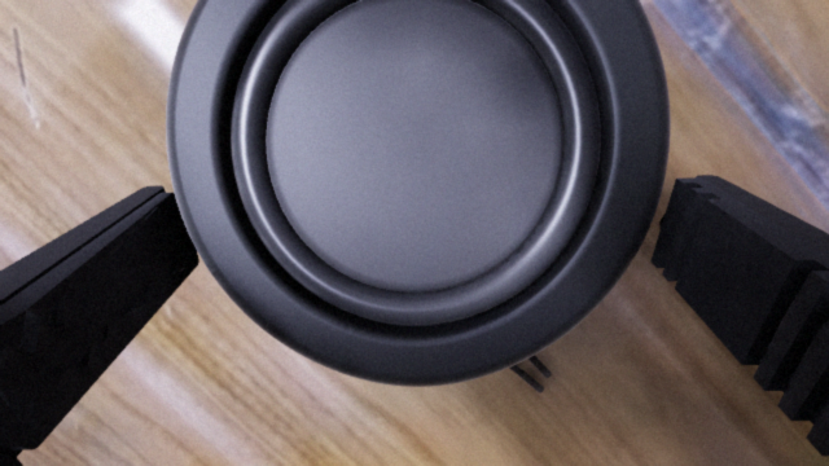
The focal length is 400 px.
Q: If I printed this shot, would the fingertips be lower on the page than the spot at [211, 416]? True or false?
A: False
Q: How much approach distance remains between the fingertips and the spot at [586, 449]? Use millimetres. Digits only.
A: 47
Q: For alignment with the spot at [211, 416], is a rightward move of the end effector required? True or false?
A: False
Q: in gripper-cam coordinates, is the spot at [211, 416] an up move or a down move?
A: down
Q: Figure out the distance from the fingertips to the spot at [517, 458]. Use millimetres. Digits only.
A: 155
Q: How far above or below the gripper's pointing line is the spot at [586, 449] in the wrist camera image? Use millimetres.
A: down 136
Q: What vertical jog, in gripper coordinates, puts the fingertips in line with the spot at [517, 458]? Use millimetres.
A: down 141
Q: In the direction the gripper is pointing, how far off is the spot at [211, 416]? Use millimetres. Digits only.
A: 53
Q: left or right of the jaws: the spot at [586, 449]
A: right
